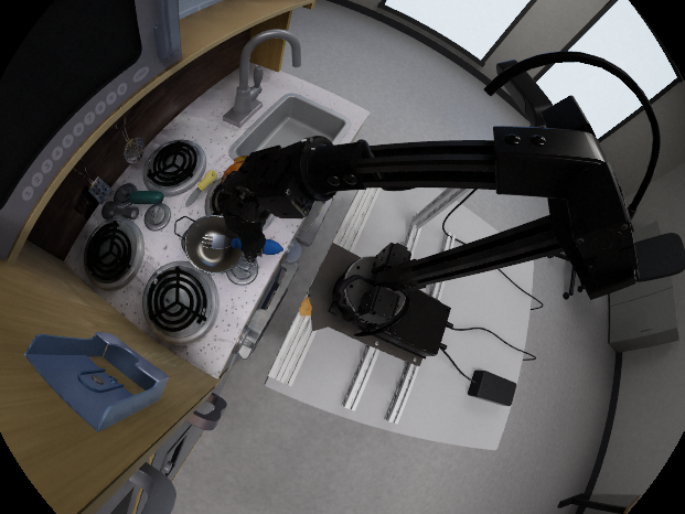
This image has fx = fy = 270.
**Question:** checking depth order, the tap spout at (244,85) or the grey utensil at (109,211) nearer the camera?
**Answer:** The grey utensil

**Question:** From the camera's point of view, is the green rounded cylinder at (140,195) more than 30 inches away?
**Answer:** No

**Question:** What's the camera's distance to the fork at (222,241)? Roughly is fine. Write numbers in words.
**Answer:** Sixteen inches

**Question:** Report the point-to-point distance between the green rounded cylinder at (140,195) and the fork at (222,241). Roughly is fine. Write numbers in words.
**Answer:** Seven inches

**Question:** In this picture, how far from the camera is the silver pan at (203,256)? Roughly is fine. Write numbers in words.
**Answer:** Fifteen inches

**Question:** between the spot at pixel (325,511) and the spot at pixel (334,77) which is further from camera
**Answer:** The spot at pixel (334,77)

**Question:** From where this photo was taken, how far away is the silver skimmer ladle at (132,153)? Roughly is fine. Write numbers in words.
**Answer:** Thirteen inches

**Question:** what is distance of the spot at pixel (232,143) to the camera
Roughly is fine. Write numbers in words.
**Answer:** Nineteen inches

